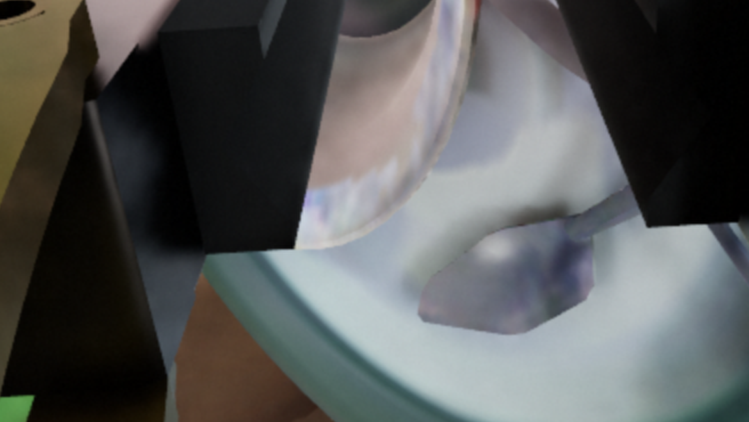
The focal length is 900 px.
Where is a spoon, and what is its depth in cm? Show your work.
Position in the image: (500, 267)
Edge pixels: (511, 226), (556, 315)
Size in pixels = sqrt((556 - 511)^2 + (315 - 226)^2) = 100 px
True size: about 2.4 cm
Depth = focal length * true size / size in pixels = 900 * 2.4 / 100 = 21.6 cm
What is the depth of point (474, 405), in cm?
23.9
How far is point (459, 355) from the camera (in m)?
0.244
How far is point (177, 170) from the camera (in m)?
0.069
